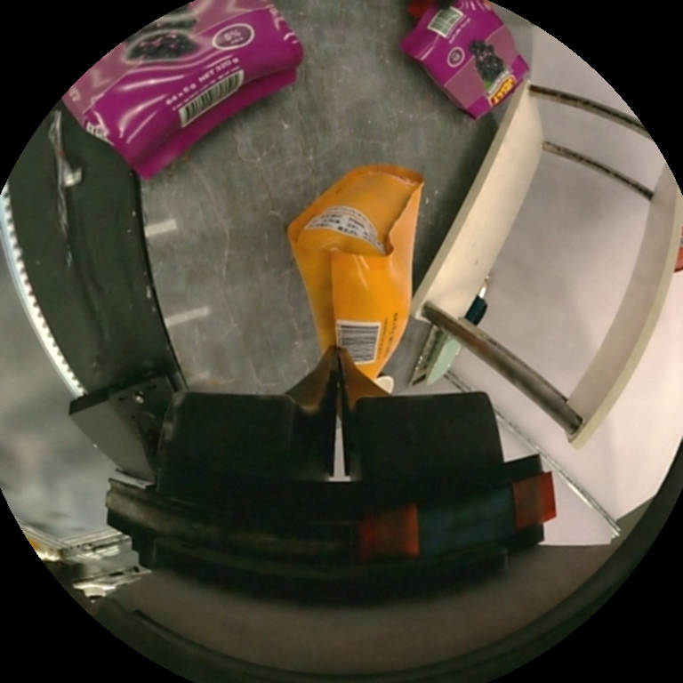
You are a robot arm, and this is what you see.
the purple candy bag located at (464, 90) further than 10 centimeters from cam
Yes

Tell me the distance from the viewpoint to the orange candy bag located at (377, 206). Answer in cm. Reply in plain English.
Estimated at 13.2 centimeters.

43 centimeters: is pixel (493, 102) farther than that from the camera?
No

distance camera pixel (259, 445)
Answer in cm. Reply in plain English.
Approximately 3.1 centimeters.

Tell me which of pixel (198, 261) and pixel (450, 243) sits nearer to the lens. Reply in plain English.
Looks like pixel (198, 261).

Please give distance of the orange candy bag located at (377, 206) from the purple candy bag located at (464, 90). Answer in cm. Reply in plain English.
I'd say 25.4 centimeters.

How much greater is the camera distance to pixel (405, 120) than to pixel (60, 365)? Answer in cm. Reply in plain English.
My estimate is 8.0 centimeters.

